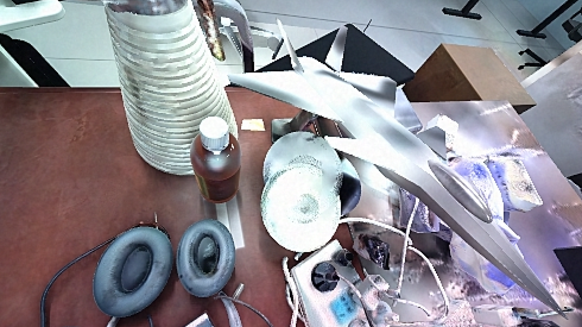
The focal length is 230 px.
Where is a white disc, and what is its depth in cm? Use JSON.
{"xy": [305, 201], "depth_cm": 31.4}
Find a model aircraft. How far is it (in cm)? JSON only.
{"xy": [378, 129], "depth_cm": 20.2}
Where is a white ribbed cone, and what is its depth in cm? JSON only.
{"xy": [182, 63], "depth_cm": 23.9}
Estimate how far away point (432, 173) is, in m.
0.165
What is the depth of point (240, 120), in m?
0.448
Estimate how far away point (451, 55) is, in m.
1.013
